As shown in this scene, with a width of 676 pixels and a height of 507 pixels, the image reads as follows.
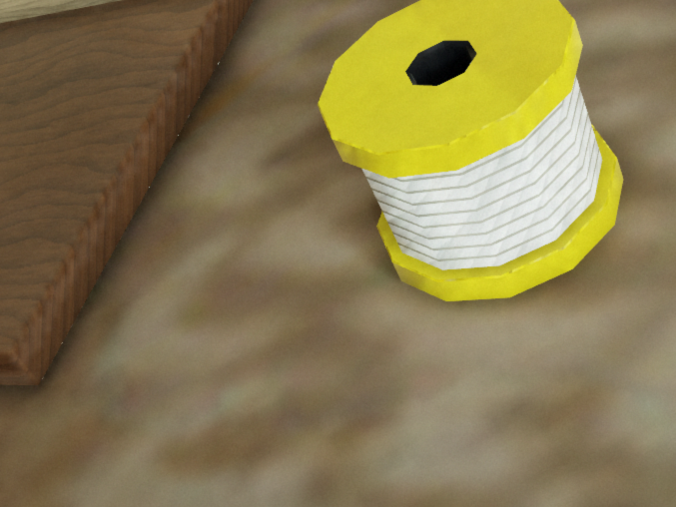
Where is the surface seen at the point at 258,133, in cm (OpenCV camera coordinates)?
(-1.9, -2.9, 31.0)

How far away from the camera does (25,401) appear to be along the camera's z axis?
271 millimetres

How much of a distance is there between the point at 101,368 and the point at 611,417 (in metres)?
0.111

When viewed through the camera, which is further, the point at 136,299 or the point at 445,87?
the point at 136,299

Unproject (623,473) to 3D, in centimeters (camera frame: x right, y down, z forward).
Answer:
(4.5, 3.5, 20.3)

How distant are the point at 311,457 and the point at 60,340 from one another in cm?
7.7

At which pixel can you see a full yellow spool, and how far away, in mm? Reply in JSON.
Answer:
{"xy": [506, 187], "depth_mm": 226}

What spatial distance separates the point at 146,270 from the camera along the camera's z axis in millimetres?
288

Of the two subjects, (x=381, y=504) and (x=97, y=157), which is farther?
(x=97, y=157)

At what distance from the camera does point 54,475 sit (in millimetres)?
250

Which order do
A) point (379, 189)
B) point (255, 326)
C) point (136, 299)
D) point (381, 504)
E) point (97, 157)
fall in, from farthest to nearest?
point (97, 157) → point (136, 299) → point (255, 326) → point (379, 189) → point (381, 504)

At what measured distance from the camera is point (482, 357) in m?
0.231

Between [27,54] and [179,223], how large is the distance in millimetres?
97

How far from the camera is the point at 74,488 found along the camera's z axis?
246 millimetres

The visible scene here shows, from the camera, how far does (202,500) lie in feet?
0.758

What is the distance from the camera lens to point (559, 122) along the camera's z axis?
22.6 centimetres

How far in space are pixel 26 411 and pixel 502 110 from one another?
122 mm

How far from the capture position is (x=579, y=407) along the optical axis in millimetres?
215
